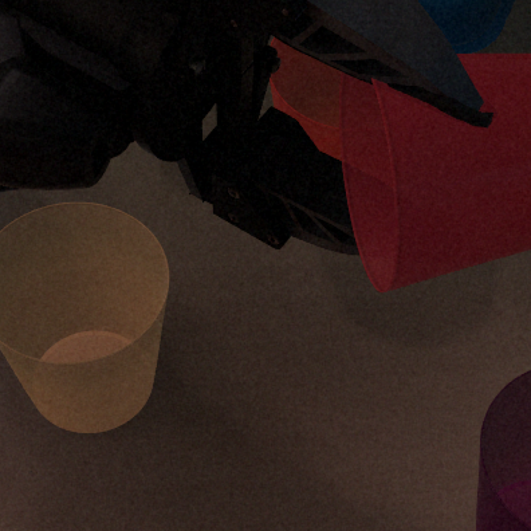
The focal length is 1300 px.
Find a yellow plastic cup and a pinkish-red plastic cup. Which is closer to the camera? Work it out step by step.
Yellow plastic cup: at (32, 284), depth ≈ 56.3 cm
Pinkish-red plastic cup: at (397, 158), depth ≈ 38.0 cm
Depths: 38.0 < 56.3
Closer to the camera: pinkish-red plastic cup
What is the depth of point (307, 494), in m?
0.564
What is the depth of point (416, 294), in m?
0.618
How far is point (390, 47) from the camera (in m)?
0.377
